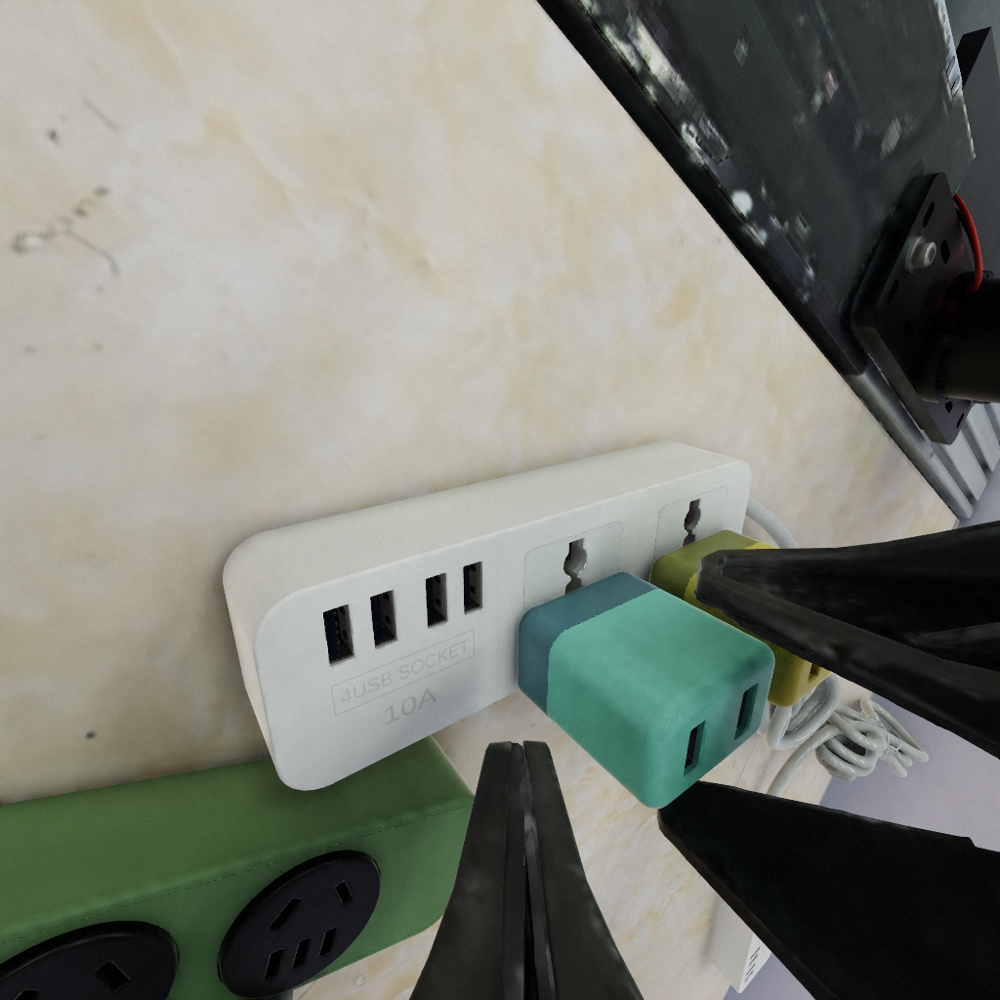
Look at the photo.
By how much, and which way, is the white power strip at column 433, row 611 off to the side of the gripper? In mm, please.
18 mm to the left
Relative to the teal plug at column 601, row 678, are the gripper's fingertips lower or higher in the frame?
lower
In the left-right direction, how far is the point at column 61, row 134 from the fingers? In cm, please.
7.3 cm to the left
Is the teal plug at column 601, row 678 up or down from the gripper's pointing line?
up
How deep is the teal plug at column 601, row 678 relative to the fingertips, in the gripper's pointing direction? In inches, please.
0.7 in
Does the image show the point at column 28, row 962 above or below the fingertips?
below
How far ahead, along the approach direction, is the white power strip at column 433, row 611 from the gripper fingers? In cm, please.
3.1 cm
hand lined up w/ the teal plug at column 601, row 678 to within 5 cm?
yes
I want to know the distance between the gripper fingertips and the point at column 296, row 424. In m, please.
0.089 m
